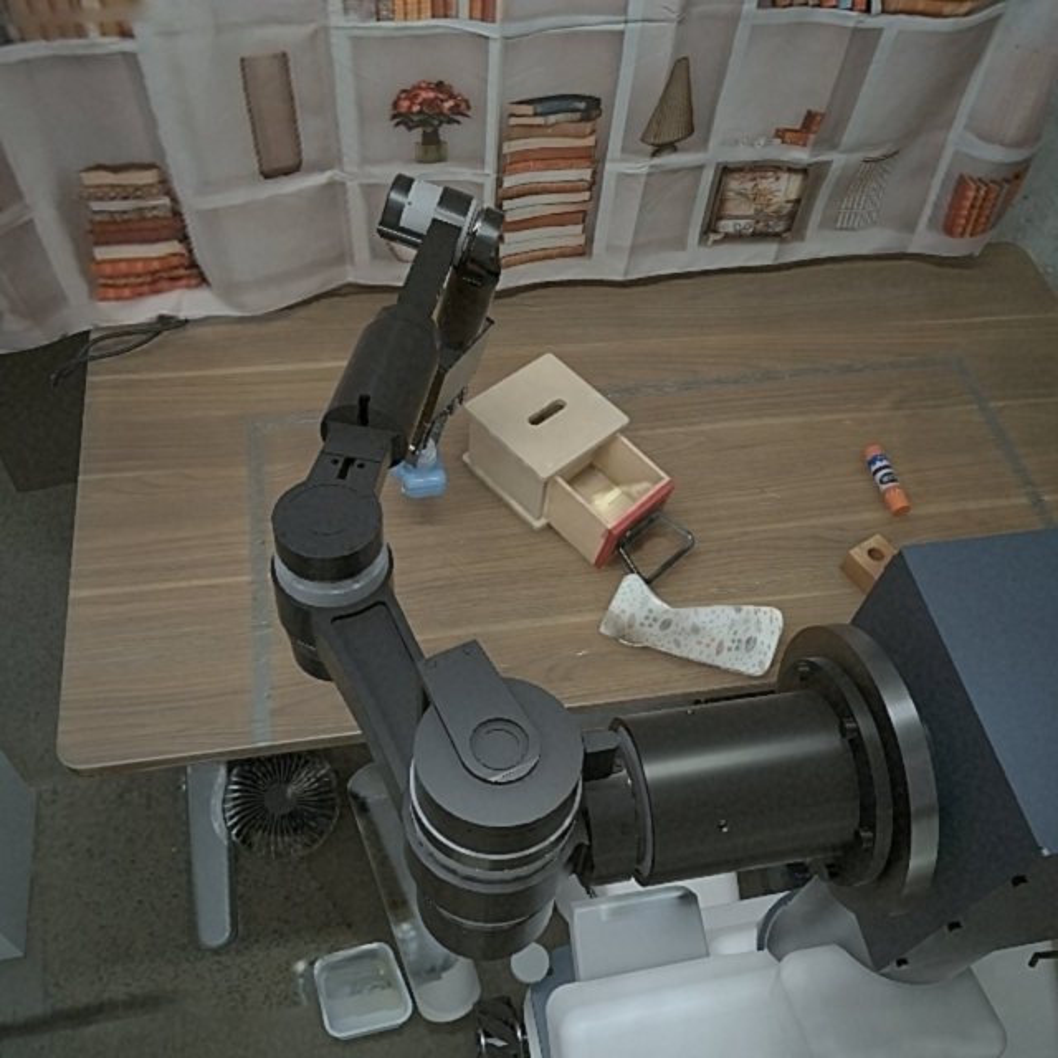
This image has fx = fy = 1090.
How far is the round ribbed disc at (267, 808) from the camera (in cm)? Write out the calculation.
Physical size ≈ 20.6 cm
Edges: (223, 814), (340, 799)
Size in pixels = √((340 − 223)² + (814 − 799)²) = 118 px
Depth = focal length × physical size / size in pixels = 1090 × 20.6 / 118 = 190.3 cm
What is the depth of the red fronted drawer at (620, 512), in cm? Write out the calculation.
Physical size ≈ 14.1 cm
Edges: (582, 553), (660, 470)
Size in pixels = √((660 − 582)² + (553 − 470)²) = 114 px
Depth = focal length × physical size / size in pixels = 1090 × 14.1 / 114 = 134.8 cm
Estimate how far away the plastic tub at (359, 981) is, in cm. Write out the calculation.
Physical size ≈ 13.9 cm
Edges: (319, 1001), (403, 981)
Size in pixels = √((403 − 319)² + (1001 − 981)²) = 86 px
Depth = focal length × physical size / size in pixels = 1090 × 13.9 / 86 = 176.2 cm
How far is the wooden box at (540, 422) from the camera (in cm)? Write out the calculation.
Physical size ≈ 18.2 cm
Edges: (488, 485), (579, 377)
Size in pixels = √((579 − 488)² + (485 − 377)²) = 141 px
Depth = focal length × physical size / size in pixels = 1090 × 18.2 / 141 = 140.7 cm
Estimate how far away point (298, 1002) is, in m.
1.84
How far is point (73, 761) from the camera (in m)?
1.15
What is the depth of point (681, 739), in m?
0.58
